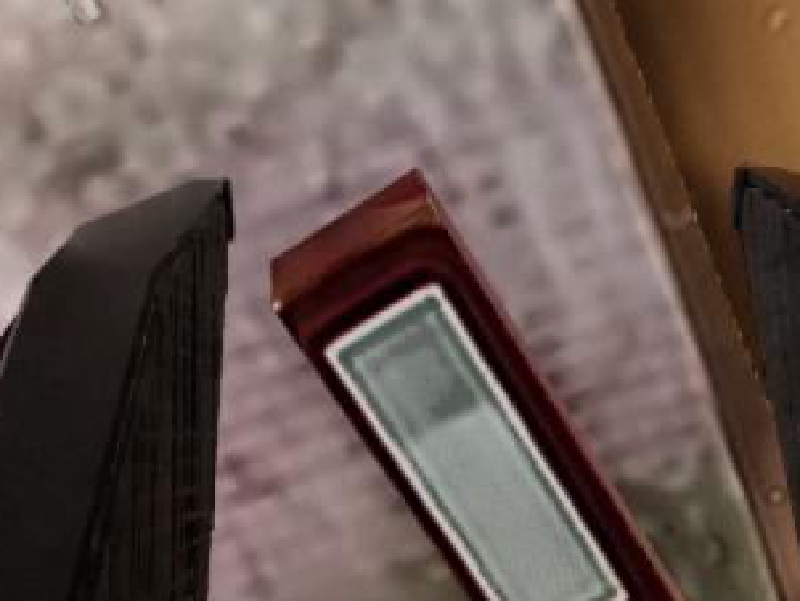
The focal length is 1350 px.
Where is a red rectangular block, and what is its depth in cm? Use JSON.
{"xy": [554, 536], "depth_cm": 14.1}
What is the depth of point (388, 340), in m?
0.133
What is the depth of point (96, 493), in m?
0.062
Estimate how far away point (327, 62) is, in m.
0.135
